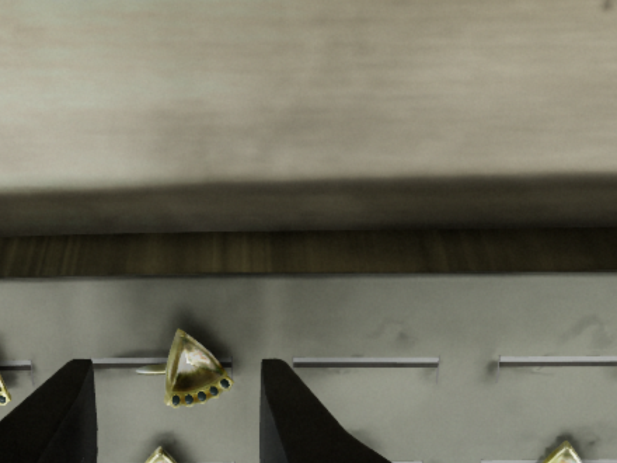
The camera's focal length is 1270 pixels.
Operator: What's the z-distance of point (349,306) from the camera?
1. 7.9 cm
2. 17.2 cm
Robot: 2
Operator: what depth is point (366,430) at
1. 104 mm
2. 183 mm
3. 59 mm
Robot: 2
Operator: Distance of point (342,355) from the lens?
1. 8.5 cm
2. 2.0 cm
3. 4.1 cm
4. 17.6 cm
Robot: 4
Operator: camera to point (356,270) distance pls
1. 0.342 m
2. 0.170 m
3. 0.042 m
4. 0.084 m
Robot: 2
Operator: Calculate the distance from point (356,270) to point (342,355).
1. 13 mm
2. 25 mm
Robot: 1
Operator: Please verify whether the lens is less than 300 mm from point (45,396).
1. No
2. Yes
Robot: 2
